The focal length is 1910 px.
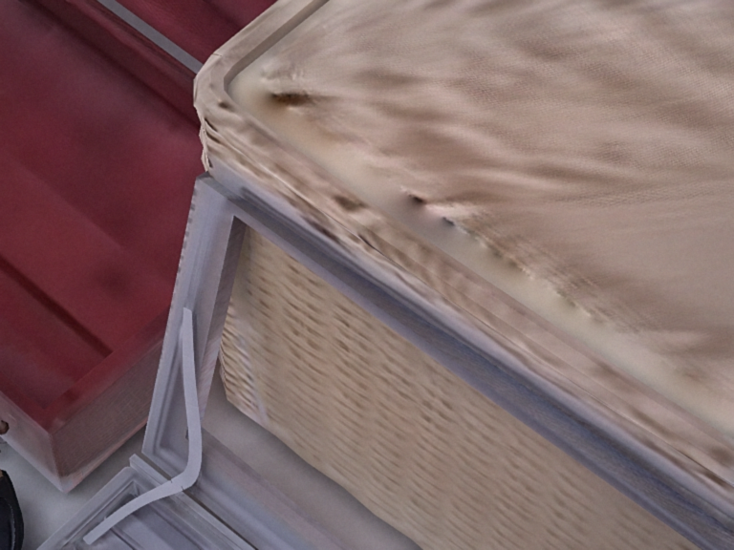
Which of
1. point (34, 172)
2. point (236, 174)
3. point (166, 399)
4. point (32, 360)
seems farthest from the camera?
point (34, 172)

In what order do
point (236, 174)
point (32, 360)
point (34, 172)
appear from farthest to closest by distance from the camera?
point (34, 172), point (32, 360), point (236, 174)

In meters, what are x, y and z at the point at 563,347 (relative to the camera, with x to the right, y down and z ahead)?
(0.077, 0.028, 0.753)

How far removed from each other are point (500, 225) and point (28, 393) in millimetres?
326

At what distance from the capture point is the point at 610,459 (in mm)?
773

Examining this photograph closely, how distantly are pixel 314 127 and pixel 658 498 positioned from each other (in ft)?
0.702

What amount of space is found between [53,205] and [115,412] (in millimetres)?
155

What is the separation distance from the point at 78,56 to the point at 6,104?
5.4 centimetres

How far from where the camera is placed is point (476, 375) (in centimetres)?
79.4

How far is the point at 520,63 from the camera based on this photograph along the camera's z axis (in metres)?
0.842

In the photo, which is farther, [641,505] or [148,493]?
[148,493]

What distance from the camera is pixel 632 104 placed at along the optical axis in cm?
83.1

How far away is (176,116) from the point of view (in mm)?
1109

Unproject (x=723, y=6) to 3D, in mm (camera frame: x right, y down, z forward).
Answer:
(161, -122, 864)

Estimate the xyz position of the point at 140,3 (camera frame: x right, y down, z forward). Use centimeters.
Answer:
(-13.0, -15.5, 109.4)

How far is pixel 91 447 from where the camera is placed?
979 millimetres

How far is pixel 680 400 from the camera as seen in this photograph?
74.9cm

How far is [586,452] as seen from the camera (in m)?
0.774

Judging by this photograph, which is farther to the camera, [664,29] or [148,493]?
[148,493]

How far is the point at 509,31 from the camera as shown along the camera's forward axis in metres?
0.852

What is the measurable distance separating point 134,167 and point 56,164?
1.74 inches

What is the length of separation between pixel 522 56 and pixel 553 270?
11.4cm

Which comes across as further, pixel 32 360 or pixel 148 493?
pixel 32 360
